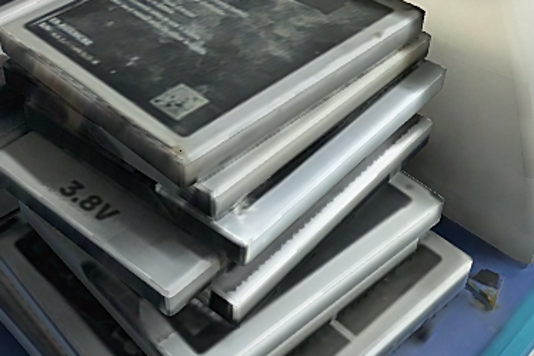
[INFO] the battery at pixel (109, 230) width (real) (cm): 1.3
